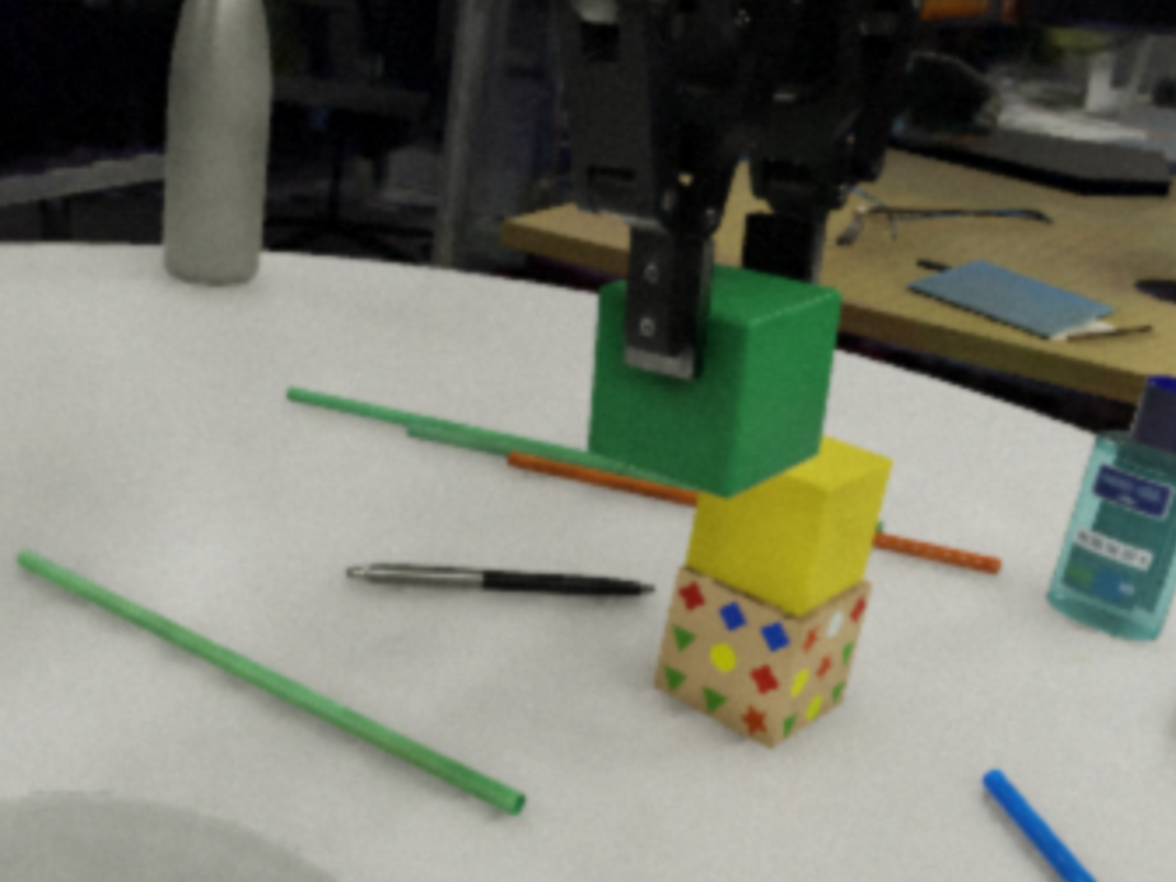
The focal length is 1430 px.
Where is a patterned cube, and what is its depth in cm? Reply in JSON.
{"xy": [712, 645], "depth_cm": 53.7}
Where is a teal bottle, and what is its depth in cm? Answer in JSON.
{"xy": [1156, 530], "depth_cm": 61.6}
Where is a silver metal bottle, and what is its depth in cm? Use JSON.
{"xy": [236, 78], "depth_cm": 95.5}
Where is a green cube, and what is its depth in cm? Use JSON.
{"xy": [782, 365], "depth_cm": 38.5}
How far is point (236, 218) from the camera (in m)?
0.994
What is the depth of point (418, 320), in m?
0.992
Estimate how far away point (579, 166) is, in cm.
35.3
